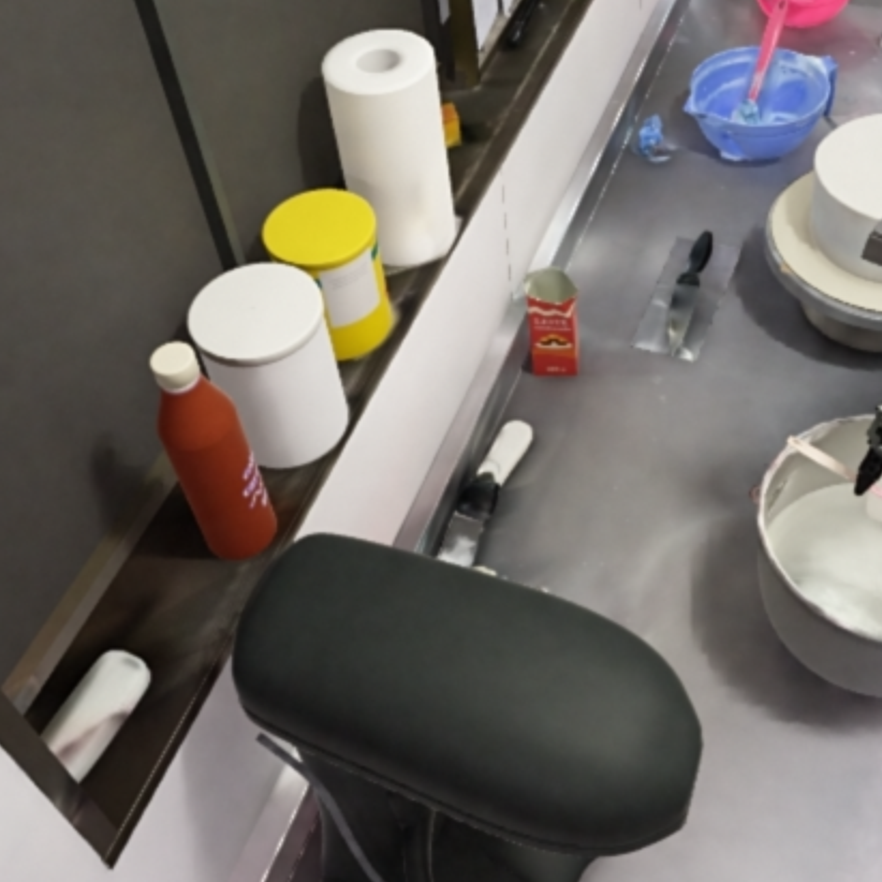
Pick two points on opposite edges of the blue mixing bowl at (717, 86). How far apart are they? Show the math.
Physical span ~ 22.3 cm
Opposite edges: (691, 91), (830, 114)
Span in the image = sqrt((830 - 691)**2 + (114 - 91)**2) = 141 px
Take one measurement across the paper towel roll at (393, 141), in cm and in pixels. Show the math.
Physical span ~ 22.5 cm
Opposite edges: (372, 32), (418, 263)
Span in the image = sqrt((418 - 372)**2 + (263 - 32)**2) = 236 px
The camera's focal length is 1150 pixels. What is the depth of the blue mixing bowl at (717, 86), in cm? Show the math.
Depth = focal length * physical span / span in the image = 1150 * 22.3 / 141 = 181.9 cm
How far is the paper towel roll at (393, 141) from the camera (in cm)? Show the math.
Depth = focal length * physical span / span in the image = 1150 * 22.5 / 236 = 109.6 cm
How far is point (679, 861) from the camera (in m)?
1.039
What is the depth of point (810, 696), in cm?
113.5
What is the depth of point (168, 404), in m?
0.807
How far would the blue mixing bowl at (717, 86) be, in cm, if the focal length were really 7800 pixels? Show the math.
Depth = focal length * physical span / span in the image = 7800 * 22.3 / 141 = 1233.6 cm
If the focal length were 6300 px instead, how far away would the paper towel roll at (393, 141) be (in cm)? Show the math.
Depth = focal length * physical span / span in the image = 6300 * 22.5 / 236 = 600.6 cm
